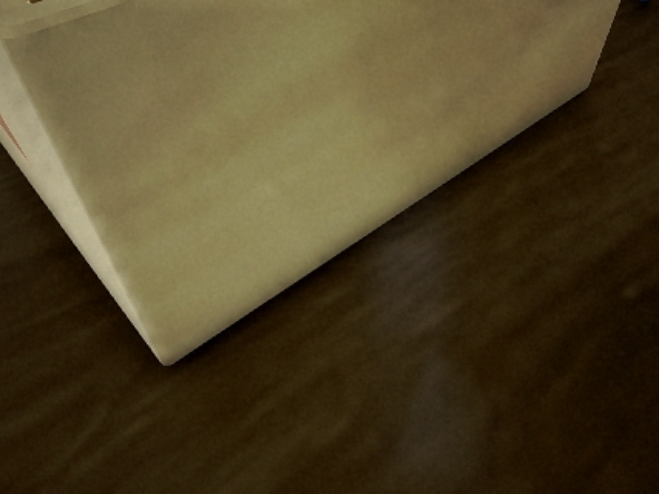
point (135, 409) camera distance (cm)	9.1
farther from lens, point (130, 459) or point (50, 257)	point (50, 257)
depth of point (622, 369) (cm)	9.4
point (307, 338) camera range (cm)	10.0
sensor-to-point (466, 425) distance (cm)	8.8
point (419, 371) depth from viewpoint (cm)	9.5
